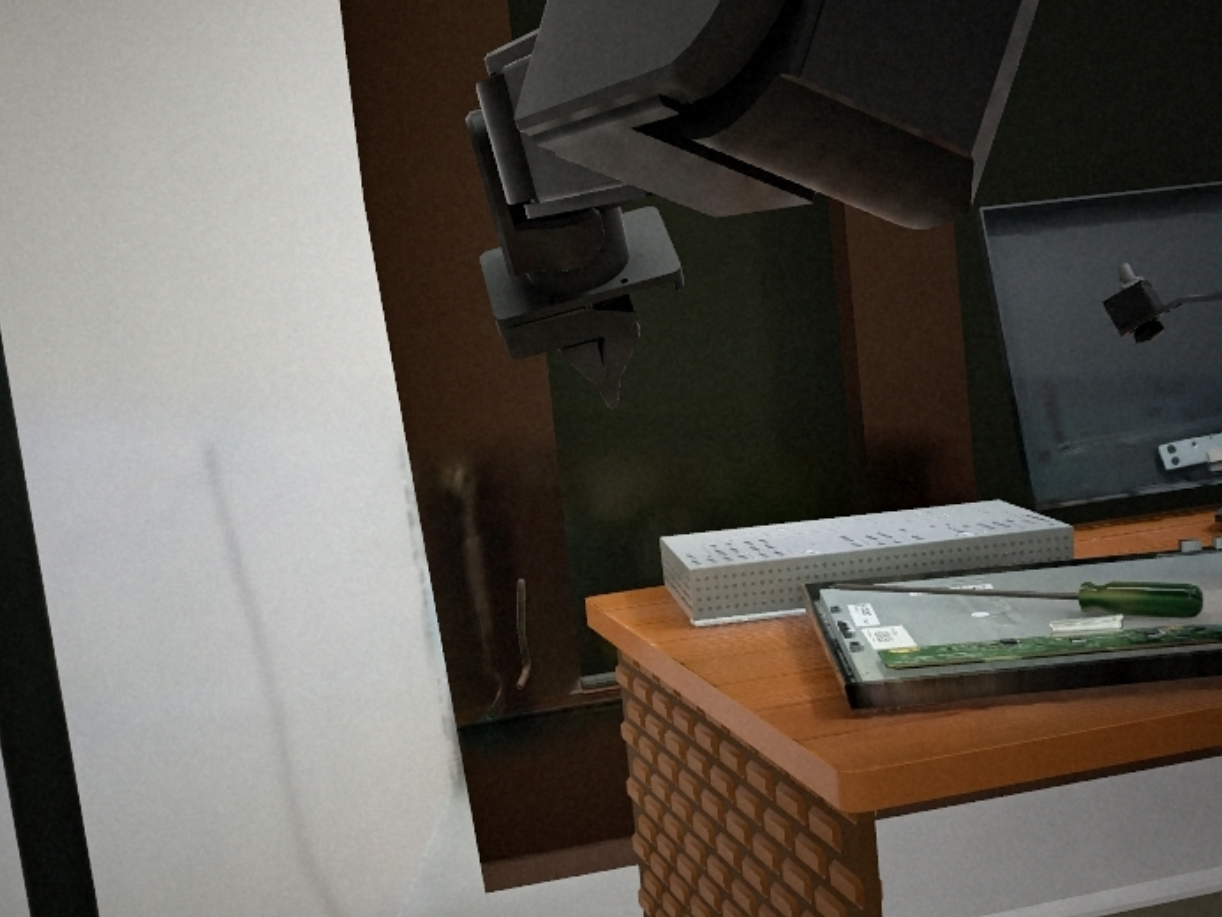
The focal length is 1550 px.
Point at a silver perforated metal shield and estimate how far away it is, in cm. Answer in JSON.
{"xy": [845, 551], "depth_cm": 97.5}
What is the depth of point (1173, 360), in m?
1.196
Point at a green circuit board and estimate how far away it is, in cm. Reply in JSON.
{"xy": [1117, 639], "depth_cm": 76.0}
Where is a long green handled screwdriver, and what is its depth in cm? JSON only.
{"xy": [1122, 603], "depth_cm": 81.1}
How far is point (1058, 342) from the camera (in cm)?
118.2
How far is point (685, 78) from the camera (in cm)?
45.6
